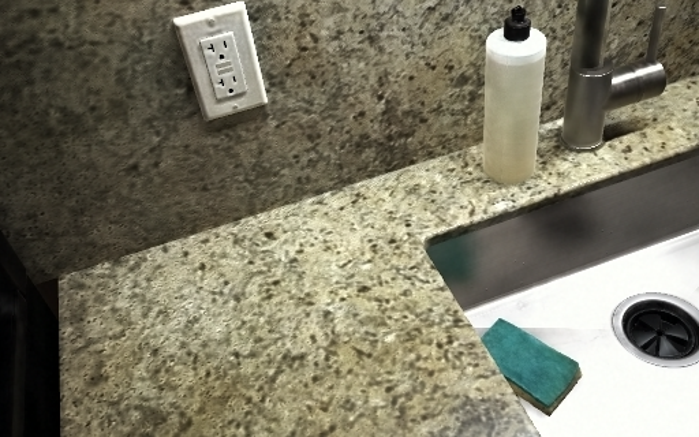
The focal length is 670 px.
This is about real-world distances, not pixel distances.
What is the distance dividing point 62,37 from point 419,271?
415 mm

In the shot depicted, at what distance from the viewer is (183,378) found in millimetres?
647

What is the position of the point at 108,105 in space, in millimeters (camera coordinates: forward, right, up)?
(660, -238, 111)

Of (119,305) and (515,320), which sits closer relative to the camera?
(119,305)

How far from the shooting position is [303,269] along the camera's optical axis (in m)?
0.734

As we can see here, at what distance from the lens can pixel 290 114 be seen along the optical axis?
0.735 meters

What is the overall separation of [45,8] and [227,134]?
214mm

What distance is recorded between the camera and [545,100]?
847mm

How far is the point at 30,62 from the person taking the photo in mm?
610

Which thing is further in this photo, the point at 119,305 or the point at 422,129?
the point at 422,129

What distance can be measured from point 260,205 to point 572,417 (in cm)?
43.0

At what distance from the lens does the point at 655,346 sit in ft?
2.684

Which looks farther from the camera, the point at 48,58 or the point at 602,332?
the point at 602,332

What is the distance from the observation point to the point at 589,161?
808 mm

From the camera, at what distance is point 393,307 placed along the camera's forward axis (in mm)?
680

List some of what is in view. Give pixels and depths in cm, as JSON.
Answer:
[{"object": "white soap bottle", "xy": [516, 86], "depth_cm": 70.1}, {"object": "faucet", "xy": [593, 14], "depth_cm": 52.6}]

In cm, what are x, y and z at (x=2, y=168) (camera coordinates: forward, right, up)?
(66.5, -34.5, 5.0)

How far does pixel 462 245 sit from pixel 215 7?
0.377 meters
